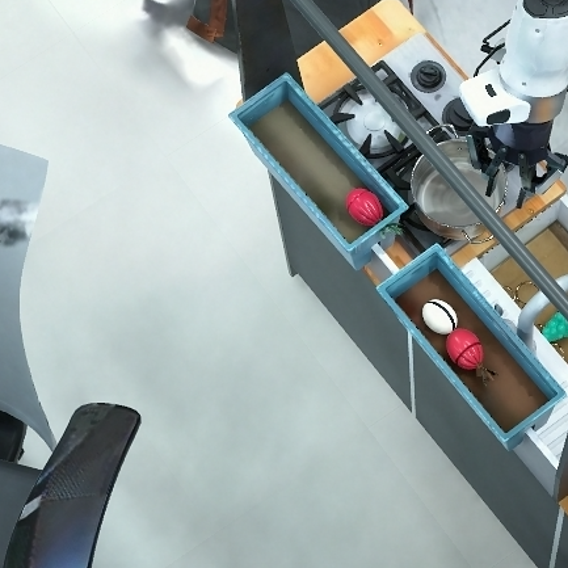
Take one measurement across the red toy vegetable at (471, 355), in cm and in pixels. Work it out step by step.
Real size ≈ 7.2 cm
Opposite edges: (450, 333), (490, 374)
Size in pixels = √((490 − 450)² + (374 − 333)²) = 57 px
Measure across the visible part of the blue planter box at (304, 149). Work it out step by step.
Real size ≈ 26.9 cm
Opposite edges: (256, 94), (389, 246)
Size in pixels = √((389 − 256)² + (246 − 94)²) = 202 px
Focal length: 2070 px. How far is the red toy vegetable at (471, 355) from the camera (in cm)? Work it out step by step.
Distance from the camera = focal length × real size / size in pixels = 2070 × 7.2 / 57 = 261.5 cm
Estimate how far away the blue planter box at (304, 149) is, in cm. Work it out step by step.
Distance from the camera = focal length × real size / size in pixels = 2070 × 26.9 / 202 = 275.7 cm
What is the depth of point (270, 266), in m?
3.47
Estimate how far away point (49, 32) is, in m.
3.67
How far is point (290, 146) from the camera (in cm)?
277.6
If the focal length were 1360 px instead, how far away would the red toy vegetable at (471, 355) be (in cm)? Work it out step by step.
Distance from the camera = focal length × real size / size in pixels = 1360 × 7.2 / 57 = 171.8 cm
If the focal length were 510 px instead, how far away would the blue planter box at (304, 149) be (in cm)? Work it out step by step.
Distance from the camera = focal length × real size / size in pixels = 510 × 26.9 / 202 = 67.9 cm
